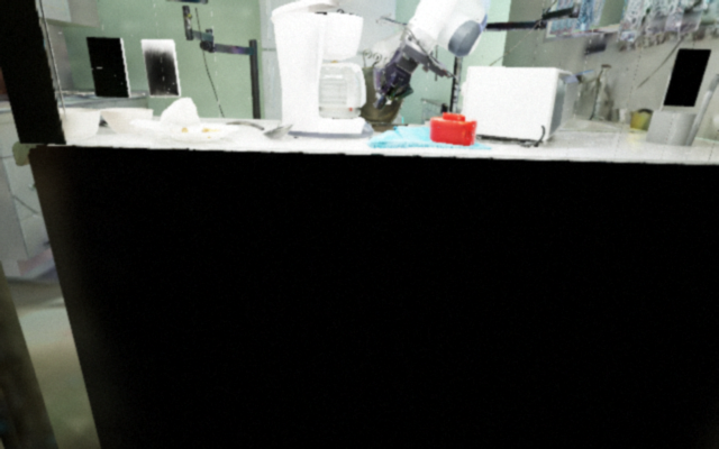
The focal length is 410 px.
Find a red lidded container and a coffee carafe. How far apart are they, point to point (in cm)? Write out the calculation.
Red lidded container: pixel (458, 130), depth ~ 101.4 cm
Coffee carafe: pixel (340, 79), depth ~ 104.8 cm
Difference in the image plane ~ 32.9 cm
Depth difference = 104.8 - 101.4 = 3.4 cm
Distance = sqrt(difference in the image plane**2 + depth difference**2) = sqrt(32.9**2 + 3.4**2) = 33.1 cm
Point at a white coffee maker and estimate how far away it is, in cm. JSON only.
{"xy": [298, 72], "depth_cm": 101.5}
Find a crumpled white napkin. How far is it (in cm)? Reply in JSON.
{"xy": [179, 112], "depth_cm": 103.6}
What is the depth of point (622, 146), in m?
1.153
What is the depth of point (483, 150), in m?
1.002
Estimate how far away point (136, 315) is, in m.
1.065
